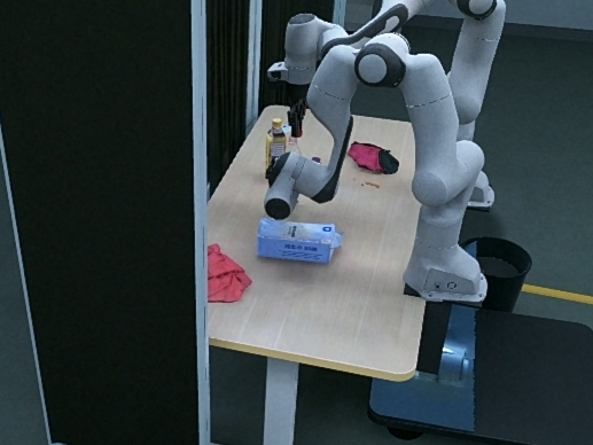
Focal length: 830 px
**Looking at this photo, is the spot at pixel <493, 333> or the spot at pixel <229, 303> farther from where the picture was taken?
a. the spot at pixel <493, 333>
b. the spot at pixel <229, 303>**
a

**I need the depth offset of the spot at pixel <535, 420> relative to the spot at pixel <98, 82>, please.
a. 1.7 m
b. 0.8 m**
b

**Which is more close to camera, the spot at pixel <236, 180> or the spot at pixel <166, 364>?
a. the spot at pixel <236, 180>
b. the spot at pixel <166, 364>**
b

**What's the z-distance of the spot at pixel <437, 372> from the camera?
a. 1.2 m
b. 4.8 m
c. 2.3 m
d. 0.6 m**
c

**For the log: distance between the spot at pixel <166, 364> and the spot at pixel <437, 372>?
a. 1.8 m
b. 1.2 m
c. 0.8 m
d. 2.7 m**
c

